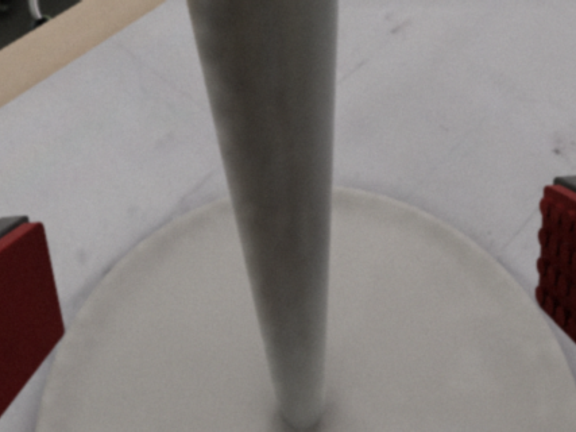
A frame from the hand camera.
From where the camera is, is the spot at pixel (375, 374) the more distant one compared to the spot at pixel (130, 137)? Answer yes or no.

No

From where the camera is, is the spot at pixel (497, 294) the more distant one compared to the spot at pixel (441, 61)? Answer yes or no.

No

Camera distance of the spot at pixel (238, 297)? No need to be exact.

About 25 cm

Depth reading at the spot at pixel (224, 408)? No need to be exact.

About 23 cm

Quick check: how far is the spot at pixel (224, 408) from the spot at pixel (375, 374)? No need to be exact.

About 6 cm

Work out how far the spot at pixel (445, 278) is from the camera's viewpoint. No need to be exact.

About 25 cm

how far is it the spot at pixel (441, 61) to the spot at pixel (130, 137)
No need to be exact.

About 18 cm

